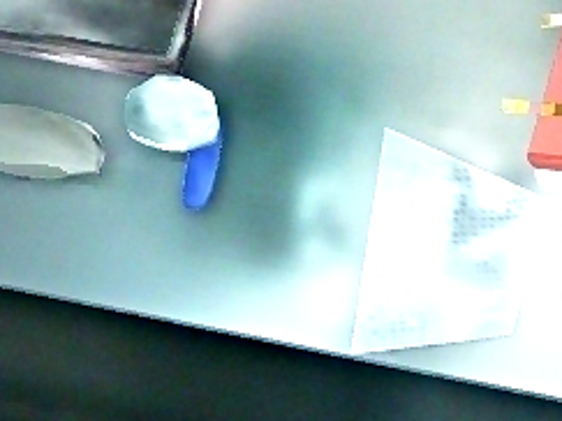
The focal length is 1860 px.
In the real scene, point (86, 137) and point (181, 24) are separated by 19 cm, point to point.
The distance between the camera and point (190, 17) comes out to 242 cm.
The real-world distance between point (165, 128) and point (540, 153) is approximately 51 cm.
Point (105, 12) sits 241 cm from the camera.
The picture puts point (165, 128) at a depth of 236 cm.
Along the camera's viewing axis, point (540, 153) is 212 cm out.
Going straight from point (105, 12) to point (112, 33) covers 3 cm.
